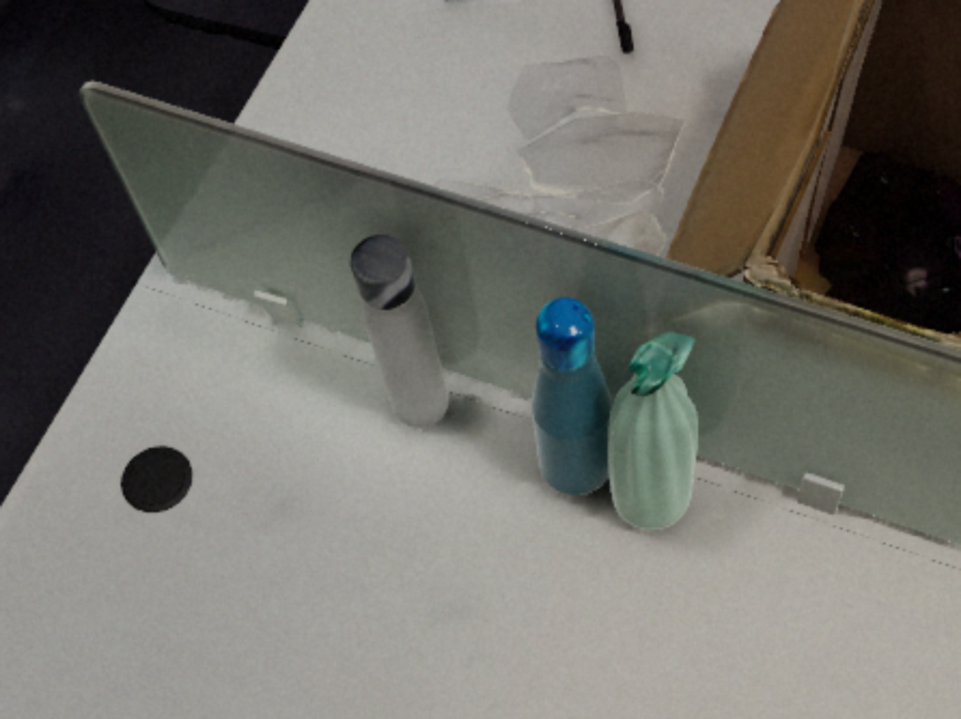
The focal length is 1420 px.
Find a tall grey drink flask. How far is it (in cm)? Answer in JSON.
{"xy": [397, 349], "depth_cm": 127.3}
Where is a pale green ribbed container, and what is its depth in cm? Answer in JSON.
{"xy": [662, 474], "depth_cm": 122.4}
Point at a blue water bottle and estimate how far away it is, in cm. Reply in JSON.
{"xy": [576, 416], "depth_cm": 122.5}
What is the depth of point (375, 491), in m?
1.393
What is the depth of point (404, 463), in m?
1.404
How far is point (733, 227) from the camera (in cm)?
116.4
